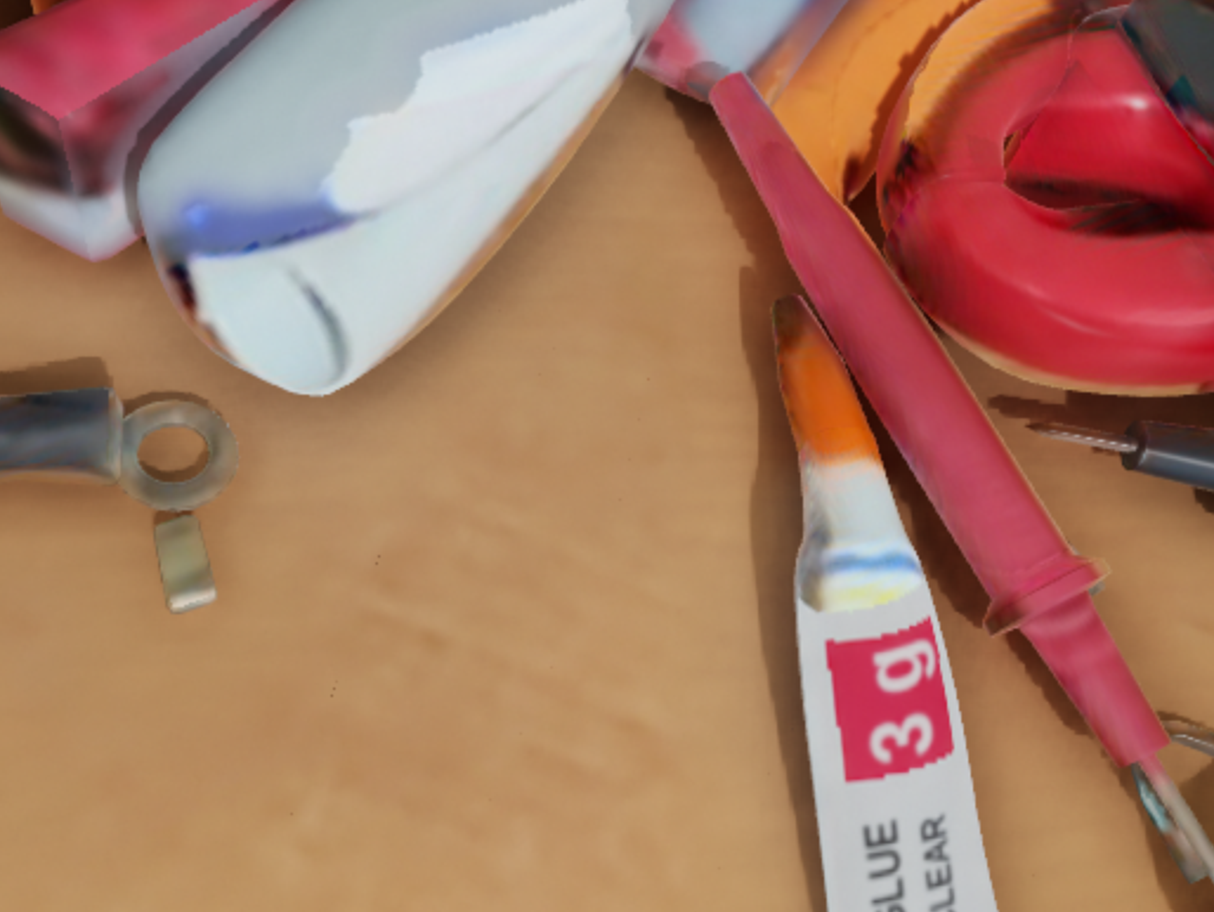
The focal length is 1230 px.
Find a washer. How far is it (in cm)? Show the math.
Pixel: (185, 414)
Edges: (123, 452), (238, 460)
Span in pixels = √((238 - 123)² + (460 - 452)²) = 115 px
True span ≈ 1.1 cm
Depth = focal length × true span / span in pixels = 1230 × 1.1 / 115 = 11.8 cm
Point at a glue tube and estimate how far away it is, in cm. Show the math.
Pixel: (919, 863)
Edges: (805, 718), (956, 701)
Span in pixels = √((956 - 805)² + (718 - 701)²) = 152 px
True span ≈ 1.6 cm
Depth = focal length × true span / span in pixels = 1230 × 1.6 / 152 = 12.9 cm
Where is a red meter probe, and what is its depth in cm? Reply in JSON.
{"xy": [856, 279], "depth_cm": 14.5}
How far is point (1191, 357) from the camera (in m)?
0.147
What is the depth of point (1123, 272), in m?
0.145
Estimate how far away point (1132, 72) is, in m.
0.155
